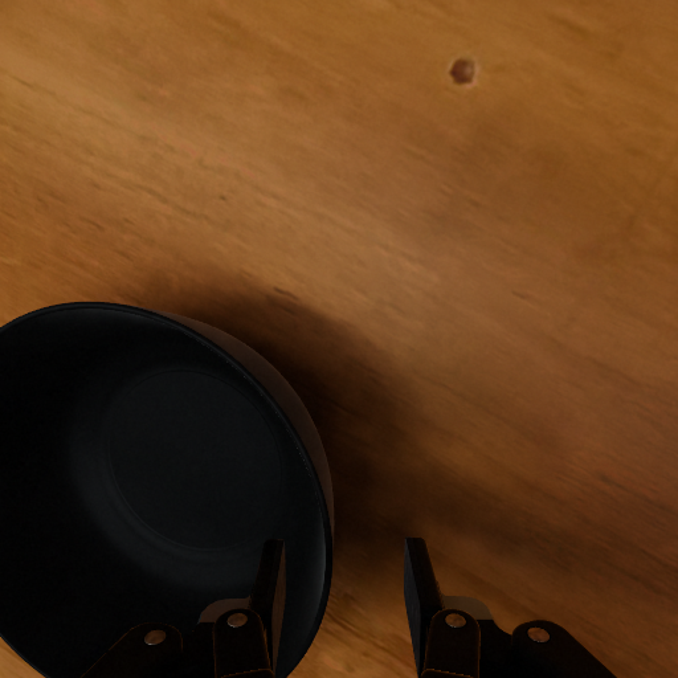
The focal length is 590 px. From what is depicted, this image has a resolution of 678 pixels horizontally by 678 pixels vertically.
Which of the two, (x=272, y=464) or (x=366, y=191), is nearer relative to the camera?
(x=366, y=191)

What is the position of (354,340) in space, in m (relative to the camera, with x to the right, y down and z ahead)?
(0.006, 0.001, 0.250)

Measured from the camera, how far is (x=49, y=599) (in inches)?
10.51

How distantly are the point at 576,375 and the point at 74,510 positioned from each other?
9.39 inches

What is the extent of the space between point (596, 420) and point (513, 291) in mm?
60

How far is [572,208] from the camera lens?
0.22 meters

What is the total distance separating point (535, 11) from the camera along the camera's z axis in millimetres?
210

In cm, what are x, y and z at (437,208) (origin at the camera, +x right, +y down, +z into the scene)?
(3.8, -5.1, 23.1)

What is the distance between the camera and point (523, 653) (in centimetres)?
13.4

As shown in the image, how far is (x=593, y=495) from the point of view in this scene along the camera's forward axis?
9.37 inches

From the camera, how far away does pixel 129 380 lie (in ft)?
0.91

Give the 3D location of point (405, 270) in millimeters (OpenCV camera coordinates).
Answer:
(27, -27, 239)

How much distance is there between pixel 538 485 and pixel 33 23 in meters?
0.29

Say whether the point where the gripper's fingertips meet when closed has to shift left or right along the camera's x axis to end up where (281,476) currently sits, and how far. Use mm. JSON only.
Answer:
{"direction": "left", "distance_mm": 28}

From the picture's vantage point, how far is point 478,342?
237 millimetres

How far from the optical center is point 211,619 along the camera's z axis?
0.15 m

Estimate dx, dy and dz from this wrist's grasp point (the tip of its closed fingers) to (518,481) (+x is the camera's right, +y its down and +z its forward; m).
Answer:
(0.072, -0.014, 0.053)

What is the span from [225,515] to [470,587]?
11.6cm

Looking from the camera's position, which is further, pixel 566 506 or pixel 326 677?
pixel 326 677

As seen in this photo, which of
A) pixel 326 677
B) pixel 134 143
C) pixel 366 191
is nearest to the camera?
pixel 366 191

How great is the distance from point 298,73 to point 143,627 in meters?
0.20

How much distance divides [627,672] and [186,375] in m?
0.23

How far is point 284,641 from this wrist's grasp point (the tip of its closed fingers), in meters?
0.06

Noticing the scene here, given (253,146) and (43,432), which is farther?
(43,432)

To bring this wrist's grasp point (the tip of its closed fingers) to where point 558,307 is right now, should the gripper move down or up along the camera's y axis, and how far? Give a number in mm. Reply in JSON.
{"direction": "up", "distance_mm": 85}

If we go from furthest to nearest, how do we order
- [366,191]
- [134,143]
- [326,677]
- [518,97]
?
[326,677], [134,143], [366,191], [518,97]

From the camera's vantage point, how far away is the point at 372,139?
9.14 inches
